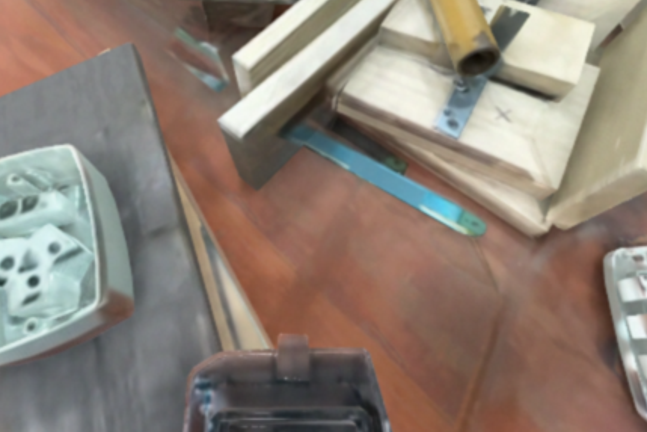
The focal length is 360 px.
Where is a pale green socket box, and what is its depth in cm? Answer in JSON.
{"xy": [18, 275], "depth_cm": 14.3}
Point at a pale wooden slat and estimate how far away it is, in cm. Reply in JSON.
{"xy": [326, 59], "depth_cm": 23.2}
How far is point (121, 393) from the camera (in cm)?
14.8
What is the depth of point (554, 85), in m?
0.25
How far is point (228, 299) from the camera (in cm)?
18.1
